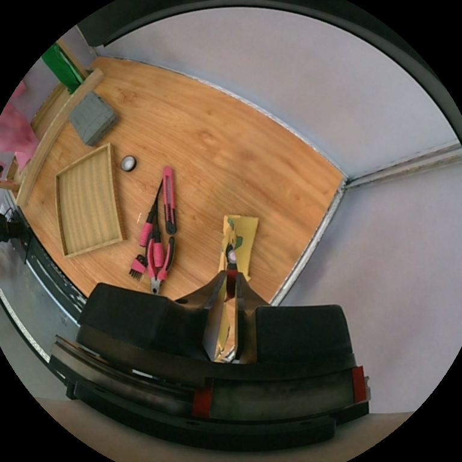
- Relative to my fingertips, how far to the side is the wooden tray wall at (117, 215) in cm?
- My estimate is 27.8 centimeters left.
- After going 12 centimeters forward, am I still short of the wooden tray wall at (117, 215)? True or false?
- True
